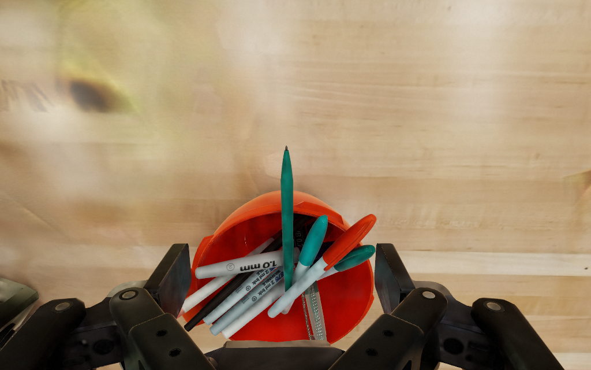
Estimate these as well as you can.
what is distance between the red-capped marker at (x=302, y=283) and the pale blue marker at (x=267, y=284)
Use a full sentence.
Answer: Taking depth into account, the red-capped marker at (x=302, y=283) and the pale blue marker at (x=267, y=284) are 3.9 cm apart.
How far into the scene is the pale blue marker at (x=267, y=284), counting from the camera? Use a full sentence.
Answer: The depth of the pale blue marker at (x=267, y=284) is 31.6 cm.
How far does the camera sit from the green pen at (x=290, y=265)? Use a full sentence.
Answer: The green pen at (x=290, y=265) has a depth from the camera of 28.8 cm.
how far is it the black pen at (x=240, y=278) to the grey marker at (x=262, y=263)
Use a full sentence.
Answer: The 3D distance between the black pen at (x=240, y=278) and the grey marker at (x=262, y=263) comes to 2.5 cm.
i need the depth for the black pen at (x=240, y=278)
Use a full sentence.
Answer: Along the camera's viewing axis, the black pen at (x=240, y=278) is 29.7 cm out.
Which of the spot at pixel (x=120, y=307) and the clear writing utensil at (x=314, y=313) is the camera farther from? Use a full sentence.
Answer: Of the two, the spot at pixel (x=120, y=307) and the clear writing utensil at (x=314, y=313), the farther is the clear writing utensil at (x=314, y=313).
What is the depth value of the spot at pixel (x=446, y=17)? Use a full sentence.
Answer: The spot at pixel (x=446, y=17) is at a depth of 29.0 cm.
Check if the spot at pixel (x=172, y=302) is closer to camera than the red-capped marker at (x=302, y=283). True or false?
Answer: true
